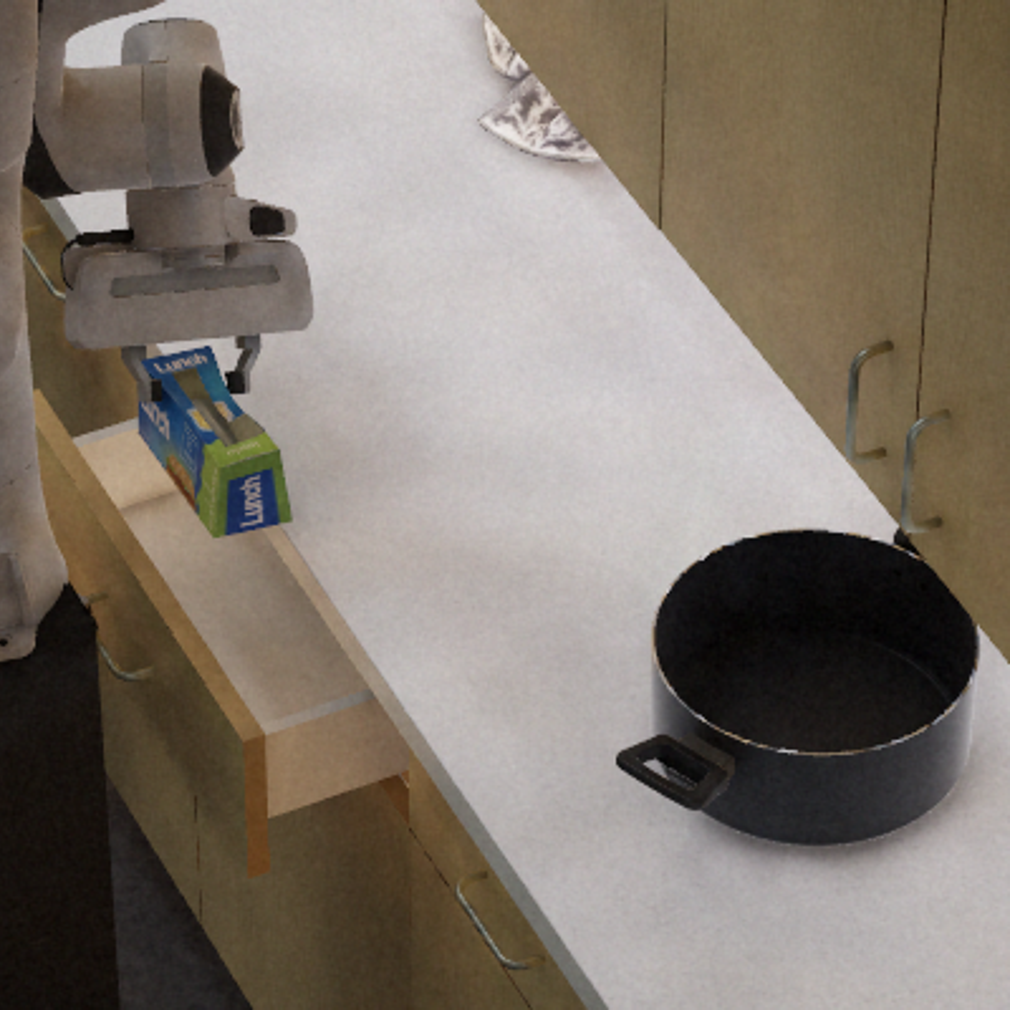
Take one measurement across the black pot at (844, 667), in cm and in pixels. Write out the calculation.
Physical span ≈ 25.4 cm
Opposite edges: (652, 636), (971, 721)
Apparent span = √((971 − 652)² + (721 − 636)²) = 330 px
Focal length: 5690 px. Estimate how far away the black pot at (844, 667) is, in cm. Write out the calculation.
Distance from the camera = focal length × physical span / apparent span = 5690 × 25.4 / 330 = 438.0 cm
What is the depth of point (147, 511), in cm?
475.3
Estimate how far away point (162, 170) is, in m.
4.382
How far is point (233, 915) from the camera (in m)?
5.089
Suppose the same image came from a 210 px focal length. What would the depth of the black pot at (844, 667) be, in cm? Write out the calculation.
Distance from the camera = focal length × physical span / apparent span = 210 × 25.4 / 330 = 16.2 cm
